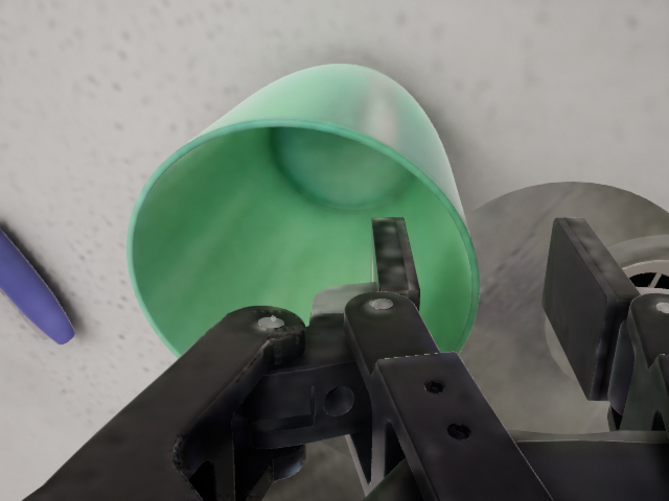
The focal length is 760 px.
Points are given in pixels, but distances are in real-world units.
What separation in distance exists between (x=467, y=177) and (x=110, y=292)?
0.139m

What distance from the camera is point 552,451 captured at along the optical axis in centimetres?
9.5

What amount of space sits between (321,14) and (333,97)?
6.0 centimetres

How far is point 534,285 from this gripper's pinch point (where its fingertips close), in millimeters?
279

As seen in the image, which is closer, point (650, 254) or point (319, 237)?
point (319, 237)

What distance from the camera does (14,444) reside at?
1.106 feet

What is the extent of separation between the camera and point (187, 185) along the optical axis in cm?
18.8

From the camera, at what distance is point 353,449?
12.5 centimetres

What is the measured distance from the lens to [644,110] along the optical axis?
0.703 feet

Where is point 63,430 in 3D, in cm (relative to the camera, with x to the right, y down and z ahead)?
(-11.7, 7.8, 32.7)

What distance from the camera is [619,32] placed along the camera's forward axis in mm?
204

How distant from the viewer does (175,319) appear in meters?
0.186

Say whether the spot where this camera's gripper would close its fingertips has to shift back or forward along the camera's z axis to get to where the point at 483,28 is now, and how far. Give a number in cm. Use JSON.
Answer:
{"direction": "forward", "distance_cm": 3.8}

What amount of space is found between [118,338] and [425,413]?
0.731 feet

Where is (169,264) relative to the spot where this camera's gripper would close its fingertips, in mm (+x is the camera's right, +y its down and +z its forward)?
(-72, 1, 16)

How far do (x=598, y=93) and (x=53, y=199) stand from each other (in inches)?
7.11

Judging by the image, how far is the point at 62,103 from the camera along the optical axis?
0.792ft

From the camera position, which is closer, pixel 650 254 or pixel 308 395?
pixel 308 395

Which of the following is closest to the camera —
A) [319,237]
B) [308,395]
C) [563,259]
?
[308,395]

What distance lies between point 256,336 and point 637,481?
0.184 ft

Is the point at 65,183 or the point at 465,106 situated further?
the point at 65,183

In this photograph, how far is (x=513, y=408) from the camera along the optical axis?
1.552 ft

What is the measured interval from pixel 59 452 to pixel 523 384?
275 millimetres

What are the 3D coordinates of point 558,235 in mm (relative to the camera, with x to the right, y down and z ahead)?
(48, -3, 162)

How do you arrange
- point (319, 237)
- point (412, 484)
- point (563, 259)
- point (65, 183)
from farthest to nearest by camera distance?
point (65, 183), point (319, 237), point (563, 259), point (412, 484)

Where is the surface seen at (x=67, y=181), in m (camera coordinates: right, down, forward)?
(-0.091, -0.024, 0.257)

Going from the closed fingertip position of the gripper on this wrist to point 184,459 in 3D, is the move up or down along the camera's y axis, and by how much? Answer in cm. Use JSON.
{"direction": "down", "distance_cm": 2.4}
